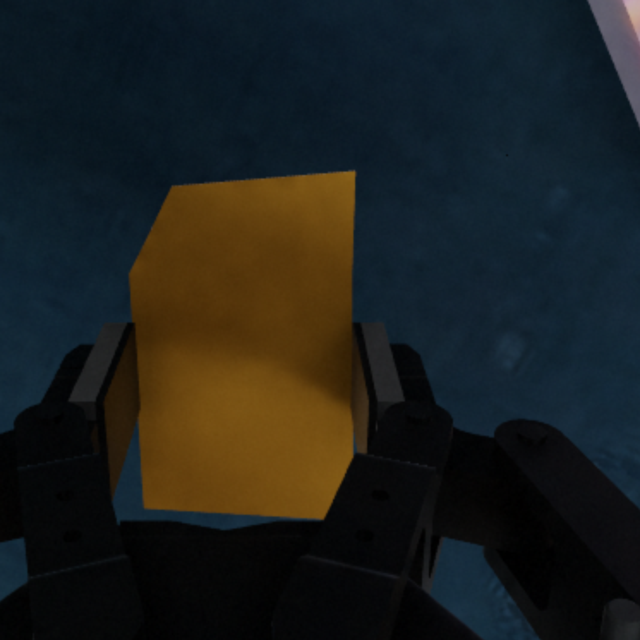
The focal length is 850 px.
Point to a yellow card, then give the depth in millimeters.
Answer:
[247,256], 181 millimeters

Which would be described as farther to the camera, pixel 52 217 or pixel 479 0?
pixel 52 217

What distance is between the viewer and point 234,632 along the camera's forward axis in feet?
0.354

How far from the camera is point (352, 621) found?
9.8 cm

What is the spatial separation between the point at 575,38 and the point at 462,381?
0.144m

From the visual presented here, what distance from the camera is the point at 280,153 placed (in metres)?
0.319

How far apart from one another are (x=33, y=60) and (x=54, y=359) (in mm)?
123

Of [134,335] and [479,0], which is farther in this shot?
[479,0]

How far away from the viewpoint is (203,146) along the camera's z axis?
1.039ft

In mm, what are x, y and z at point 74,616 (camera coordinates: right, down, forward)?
(-28, 33, 98)

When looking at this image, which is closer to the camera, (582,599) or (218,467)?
(582,599)

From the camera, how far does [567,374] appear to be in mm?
365

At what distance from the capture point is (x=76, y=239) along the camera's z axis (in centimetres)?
33.0

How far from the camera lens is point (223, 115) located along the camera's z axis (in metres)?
0.312

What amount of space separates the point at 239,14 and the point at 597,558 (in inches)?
9.28

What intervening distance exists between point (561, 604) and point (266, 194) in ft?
0.306

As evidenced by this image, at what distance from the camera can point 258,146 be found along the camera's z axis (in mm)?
318

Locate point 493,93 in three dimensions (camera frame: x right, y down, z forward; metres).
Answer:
(0.064, -0.084, 0.313)
